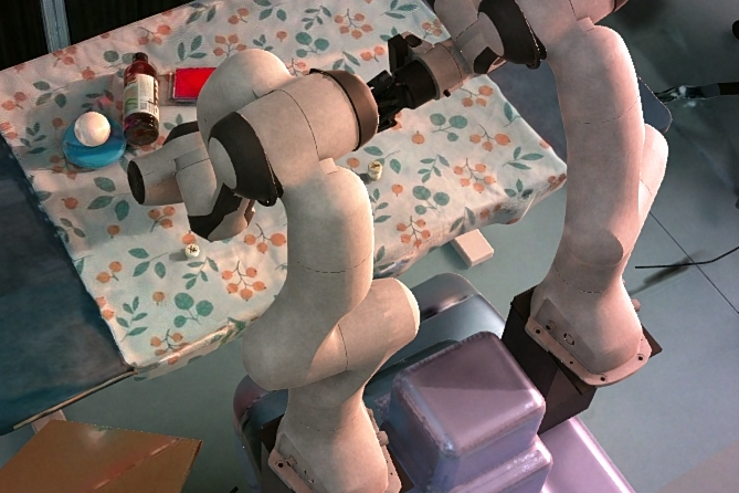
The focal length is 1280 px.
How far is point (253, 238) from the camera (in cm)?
226.4
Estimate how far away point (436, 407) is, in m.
2.07
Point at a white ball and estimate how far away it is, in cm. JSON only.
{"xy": [87, 128], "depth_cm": 230.3}
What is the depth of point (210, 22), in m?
2.54
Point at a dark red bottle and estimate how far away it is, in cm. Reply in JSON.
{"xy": [138, 81], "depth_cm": 237.2}
